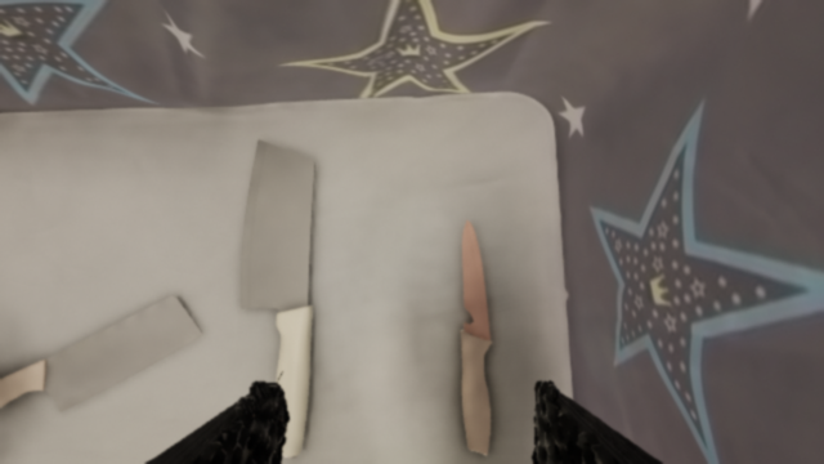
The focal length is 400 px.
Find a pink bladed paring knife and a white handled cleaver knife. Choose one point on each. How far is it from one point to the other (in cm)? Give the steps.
Pink bladed paring knife: at (474, 374), depth: about 35.2 cm
White handled cleaver knife: at (276, 246), depth: about 36.8 cm
Difference across the image: about 21.1 cm
Depth difference = 36.8 - 35.2 = 1.6 cm
Distance = sqrt(difference across the image^2 + depth difference^2) = sqrt(21.1^2 + 1.6^2) = 21.2 cm
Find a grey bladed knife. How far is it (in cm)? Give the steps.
Pixel: (168, 324)
Edge pixels: (86, 339), (110, 387)
Apparent span = sqrt((110 - 86)^2 + (387 - 339)^2) = 54 px
Physical span: about 4.9 cm
Distance = focal length * physical span / apparent span = 400 * 4.9 / 54 = 36.3 cm
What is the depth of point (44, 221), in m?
0.379
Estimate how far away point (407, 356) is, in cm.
36.6
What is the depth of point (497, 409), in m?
0.361
